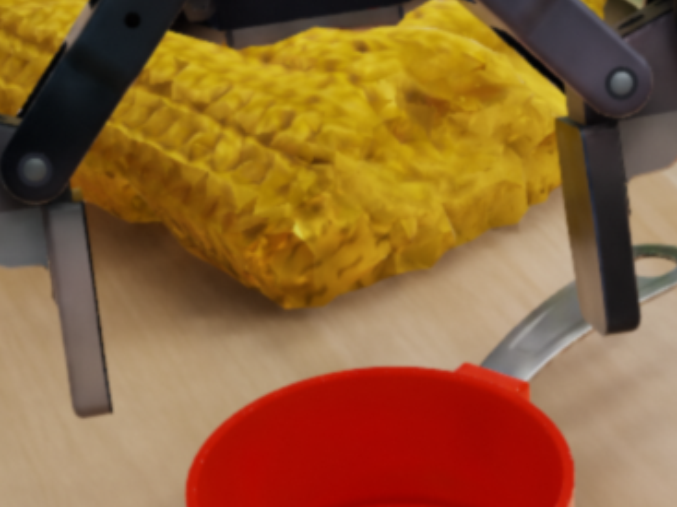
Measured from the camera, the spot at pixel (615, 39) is 0.385 metres away.
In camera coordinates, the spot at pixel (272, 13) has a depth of 0.379 metres.
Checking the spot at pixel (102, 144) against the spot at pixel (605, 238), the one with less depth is the spot at pixel (605, 238).
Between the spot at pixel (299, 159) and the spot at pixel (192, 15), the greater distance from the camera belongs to the spot at pixel (299, 159).
